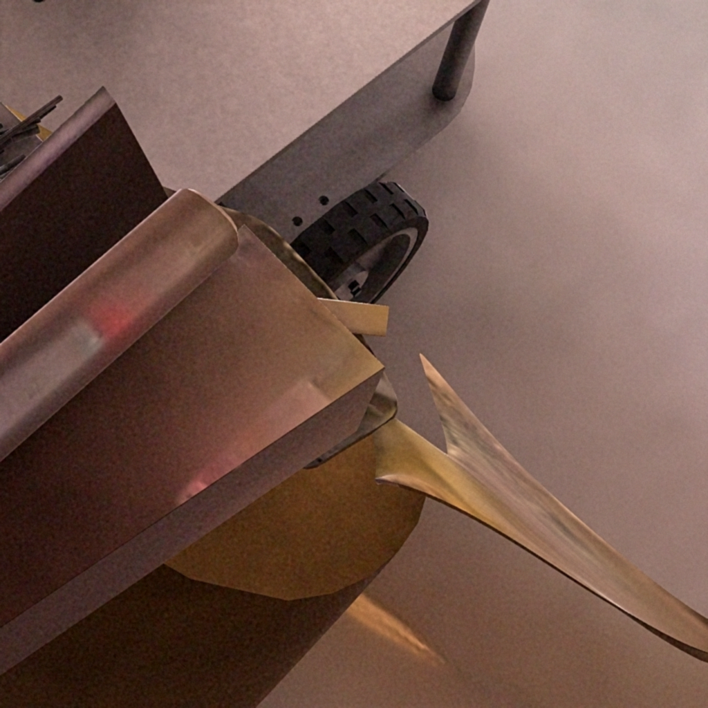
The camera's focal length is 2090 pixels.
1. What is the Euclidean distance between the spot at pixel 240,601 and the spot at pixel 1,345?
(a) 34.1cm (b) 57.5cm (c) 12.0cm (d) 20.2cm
a
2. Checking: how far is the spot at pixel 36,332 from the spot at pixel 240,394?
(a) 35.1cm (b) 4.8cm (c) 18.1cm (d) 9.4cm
d
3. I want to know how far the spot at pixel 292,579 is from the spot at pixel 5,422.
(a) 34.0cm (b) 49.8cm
a
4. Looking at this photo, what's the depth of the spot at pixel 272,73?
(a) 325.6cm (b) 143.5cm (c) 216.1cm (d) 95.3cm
b
